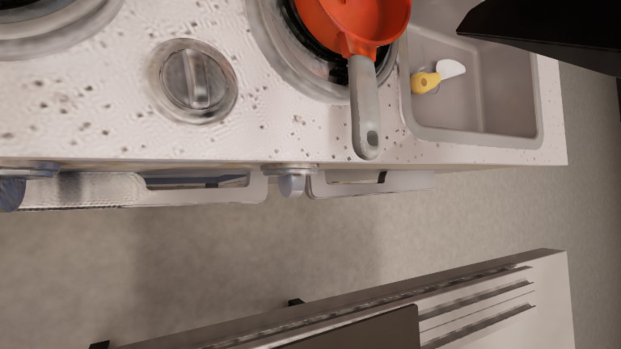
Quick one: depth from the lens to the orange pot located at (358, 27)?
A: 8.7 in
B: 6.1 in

A

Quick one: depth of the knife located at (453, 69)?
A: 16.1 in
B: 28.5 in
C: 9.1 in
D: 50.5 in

A

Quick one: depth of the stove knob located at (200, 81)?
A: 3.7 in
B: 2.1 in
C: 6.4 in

C

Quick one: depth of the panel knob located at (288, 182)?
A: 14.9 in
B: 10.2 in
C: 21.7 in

B

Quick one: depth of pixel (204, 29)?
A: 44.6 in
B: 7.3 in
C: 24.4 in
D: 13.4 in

B

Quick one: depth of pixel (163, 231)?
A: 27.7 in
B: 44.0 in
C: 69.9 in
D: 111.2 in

A

